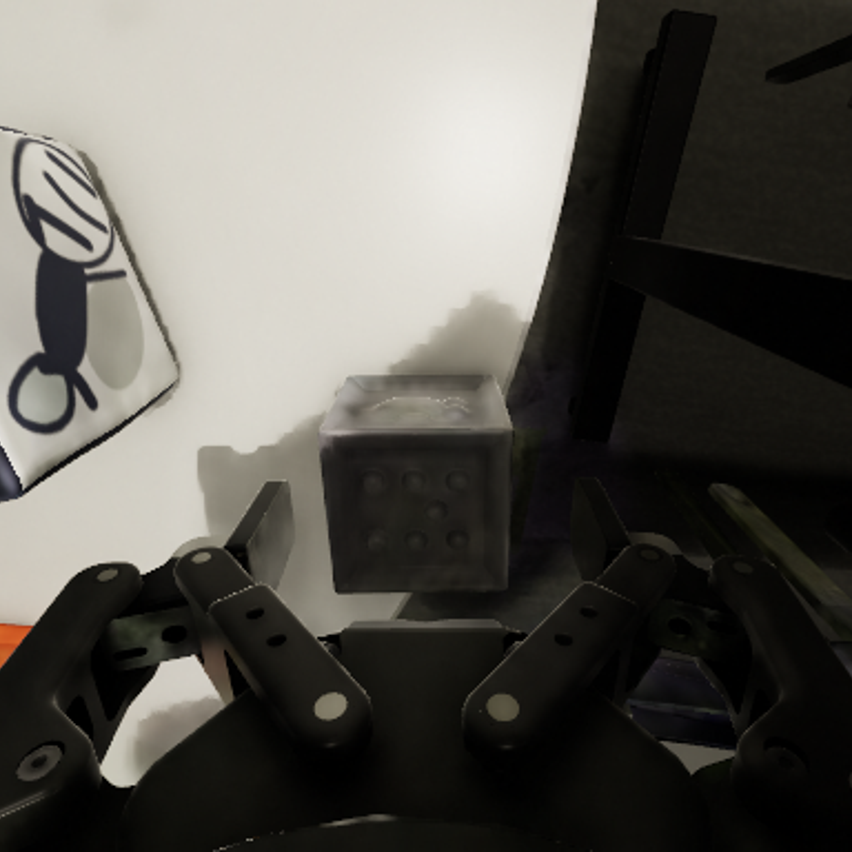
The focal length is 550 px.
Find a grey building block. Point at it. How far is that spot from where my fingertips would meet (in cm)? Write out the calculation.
Where the fingertips would meet: pixel (434, 487), depth: about 18.2 cm
Grey building block: pixel (413, 524), depth: about 16.4 cm
Forward = object depth - fingertip depth = 16.4 - 18.2 = -1.8 cm
Right of the fingertips: about -0.6 cm
Down from the fingertips: about 0.9 cm
Distance = sqrt(forward^2 + right^2 + down^2) = sqrt((-1.8)^2 + (-0.6)^2 + 0.9^2) = 2.1 cm
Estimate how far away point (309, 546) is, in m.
0.226
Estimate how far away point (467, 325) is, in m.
0.192
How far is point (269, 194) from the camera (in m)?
0.175
